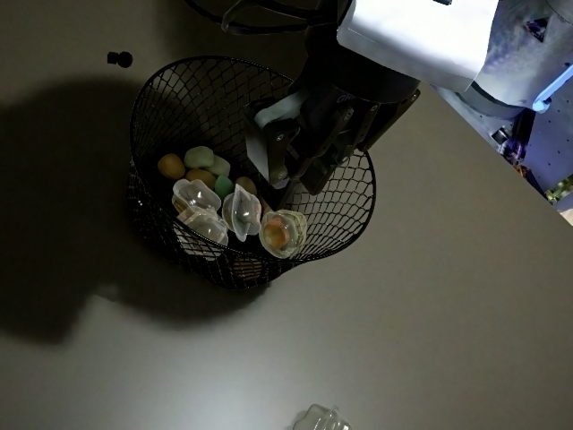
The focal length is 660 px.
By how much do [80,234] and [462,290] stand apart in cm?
37.2

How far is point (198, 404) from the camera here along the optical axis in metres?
0.497

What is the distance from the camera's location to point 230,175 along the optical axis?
60.3 cm

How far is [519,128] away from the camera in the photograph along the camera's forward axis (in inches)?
37.18

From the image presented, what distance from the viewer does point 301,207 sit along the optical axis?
0.624 metres

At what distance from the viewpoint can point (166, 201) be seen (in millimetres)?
562

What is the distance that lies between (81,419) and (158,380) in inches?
2.44

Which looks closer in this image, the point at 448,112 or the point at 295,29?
the point at 295,29

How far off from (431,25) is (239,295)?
326 millimetres

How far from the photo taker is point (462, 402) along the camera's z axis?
596 millimetres

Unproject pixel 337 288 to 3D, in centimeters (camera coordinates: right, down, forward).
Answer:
(4.7, 6.7, 59.8)

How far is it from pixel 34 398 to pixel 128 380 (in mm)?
66

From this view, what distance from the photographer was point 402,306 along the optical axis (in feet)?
2.030

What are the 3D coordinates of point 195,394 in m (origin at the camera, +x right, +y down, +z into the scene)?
(-0.069, 0.137, 0.500)

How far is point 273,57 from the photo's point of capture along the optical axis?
702 millimetres

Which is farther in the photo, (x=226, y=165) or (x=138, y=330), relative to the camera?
(x=226, y=165)

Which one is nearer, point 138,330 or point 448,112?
point 138,330
